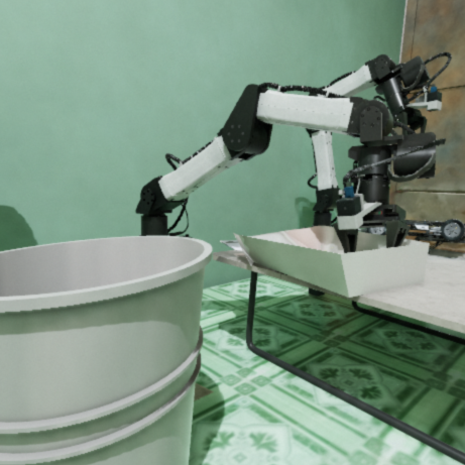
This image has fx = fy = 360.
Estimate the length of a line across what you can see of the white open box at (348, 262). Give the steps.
Physical size ≈ 34.8 cm
Edges: (240, 245), (424, 275)
Size in pixels = sqrt((424 - 240)^2 + (275 - 245)^2) = 186 px
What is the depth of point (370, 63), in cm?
107.5
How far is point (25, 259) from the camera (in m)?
0.496
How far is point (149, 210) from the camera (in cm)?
82.4
